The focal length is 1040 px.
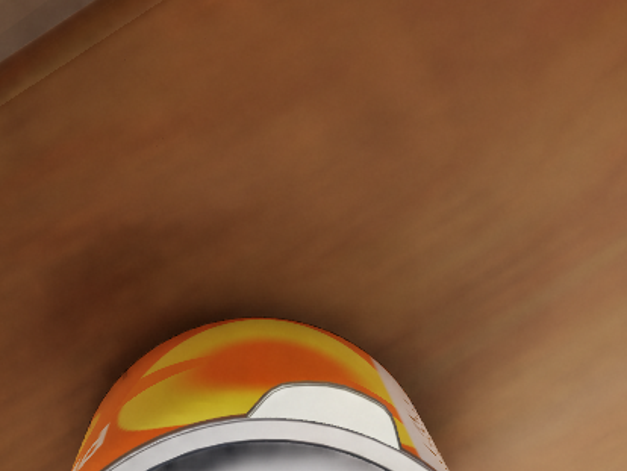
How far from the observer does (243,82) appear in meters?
0.175

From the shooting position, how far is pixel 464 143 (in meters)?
0.179

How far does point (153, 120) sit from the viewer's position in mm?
175

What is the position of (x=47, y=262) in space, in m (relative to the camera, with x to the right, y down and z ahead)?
(-0.046, 0.005, 0.177)

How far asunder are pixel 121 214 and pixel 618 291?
0.288 ft

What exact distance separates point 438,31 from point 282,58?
2.6cm

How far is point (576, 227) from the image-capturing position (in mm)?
183

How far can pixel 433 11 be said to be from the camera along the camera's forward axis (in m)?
0.176

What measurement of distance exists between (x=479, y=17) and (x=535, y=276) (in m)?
0.046

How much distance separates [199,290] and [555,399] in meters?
0.067

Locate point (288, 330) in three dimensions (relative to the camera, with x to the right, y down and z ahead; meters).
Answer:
(-0.004, 0.016, 0.173)

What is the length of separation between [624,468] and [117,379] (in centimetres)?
9.3

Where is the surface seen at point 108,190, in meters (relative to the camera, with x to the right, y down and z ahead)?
(-0.035, -0.008, 0.176)

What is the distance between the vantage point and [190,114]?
0.175 m

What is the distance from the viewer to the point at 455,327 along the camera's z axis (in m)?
0.184

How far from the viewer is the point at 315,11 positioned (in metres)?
0.174

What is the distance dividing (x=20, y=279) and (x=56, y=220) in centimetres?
1.2

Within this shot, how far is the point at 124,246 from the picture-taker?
0.582 ft
